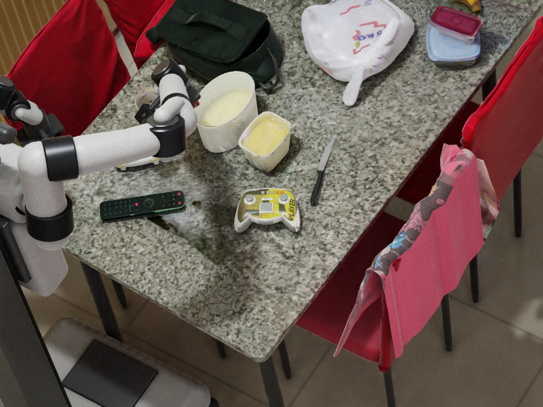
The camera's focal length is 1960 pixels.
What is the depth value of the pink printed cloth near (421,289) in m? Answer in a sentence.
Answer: The distance from the camera to the pink printed cloth near (421,289) is 4.30 m.
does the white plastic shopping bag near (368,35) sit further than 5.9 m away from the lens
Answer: no
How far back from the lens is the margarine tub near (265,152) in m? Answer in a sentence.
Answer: In this image, the depth of the margarine tub near (265,152) is roughly 4.48 m.
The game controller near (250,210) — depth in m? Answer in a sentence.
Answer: The depth at the game controller near (250,210) is 4.41 m.
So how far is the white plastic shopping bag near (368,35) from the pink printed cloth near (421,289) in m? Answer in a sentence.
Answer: The direct distance between the white plastic shopping bag near (368,35) and the pink printed cloth near (421,289) works out to 0.66 m.
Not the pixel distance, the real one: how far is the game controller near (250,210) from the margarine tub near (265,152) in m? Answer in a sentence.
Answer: From the game controller near (250,210) to the margarine tub near (265,152) it is 0.15 m.
